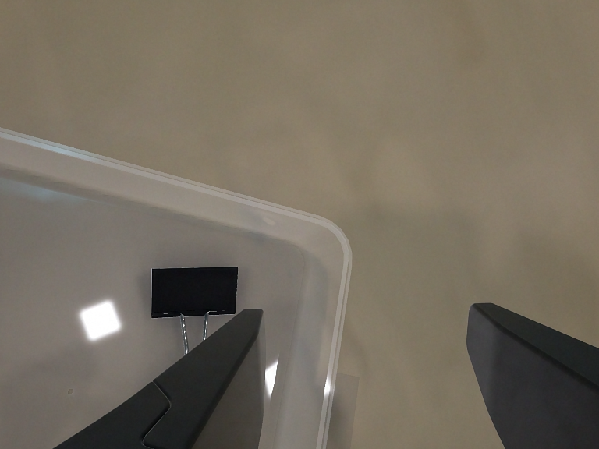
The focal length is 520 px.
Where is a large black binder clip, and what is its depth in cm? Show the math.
Position in the image: (210, 296)
Endpoints: (151, 311), (235, 310)
Size in the image = sqrt((235 - 151)**2 + (311 - 310)**2) = 84 px
Actual size ~ 3.2 cm
Depth = focal length * actual size / size in the image = 520 * 3.2 / 84 = 19.8 cm
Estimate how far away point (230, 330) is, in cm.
8.9
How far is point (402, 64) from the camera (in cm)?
27.5
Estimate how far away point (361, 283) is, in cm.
23.2
